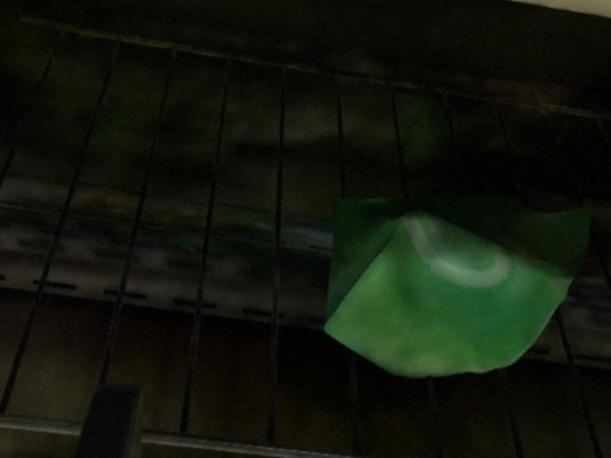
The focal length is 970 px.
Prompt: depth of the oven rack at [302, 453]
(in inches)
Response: 8.6 in.

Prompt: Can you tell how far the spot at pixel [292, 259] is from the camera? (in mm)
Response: 304 mm.

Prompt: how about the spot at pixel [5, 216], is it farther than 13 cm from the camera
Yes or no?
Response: Yes.

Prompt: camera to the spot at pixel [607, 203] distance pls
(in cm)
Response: 40.8 cm.

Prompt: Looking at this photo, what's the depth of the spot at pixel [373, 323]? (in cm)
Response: 24.2 cm.

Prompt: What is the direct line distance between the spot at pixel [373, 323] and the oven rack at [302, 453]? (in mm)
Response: 40 mm.

